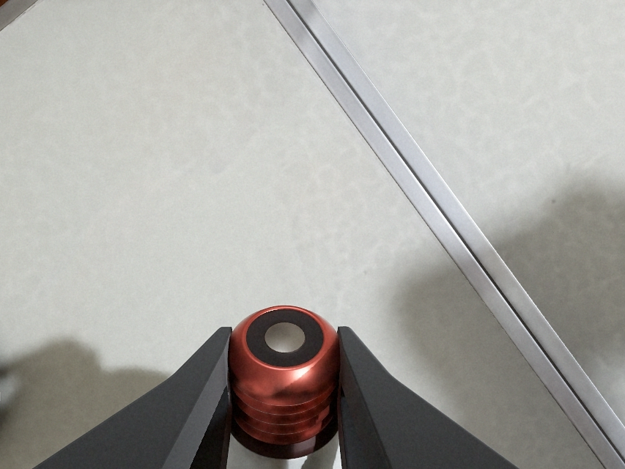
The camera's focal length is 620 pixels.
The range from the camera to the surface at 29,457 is 0.368 metres.
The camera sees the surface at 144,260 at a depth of 0.358 metres.
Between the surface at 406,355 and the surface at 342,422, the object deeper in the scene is the surface at 406,355.
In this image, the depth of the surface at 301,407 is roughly 0.135 metres.
